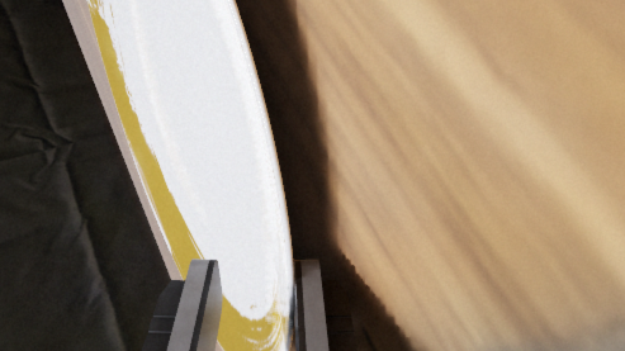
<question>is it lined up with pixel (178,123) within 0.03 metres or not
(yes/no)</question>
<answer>No</answer>
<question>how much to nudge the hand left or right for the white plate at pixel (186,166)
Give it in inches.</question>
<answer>2.0 left</answer>
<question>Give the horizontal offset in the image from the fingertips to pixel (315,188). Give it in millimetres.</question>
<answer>17 right</answer>
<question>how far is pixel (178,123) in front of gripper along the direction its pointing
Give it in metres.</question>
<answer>0.125</answer>
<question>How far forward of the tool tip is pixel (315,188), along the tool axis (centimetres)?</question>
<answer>2.1</answer>
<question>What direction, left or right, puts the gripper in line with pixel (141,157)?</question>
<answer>left</answer>
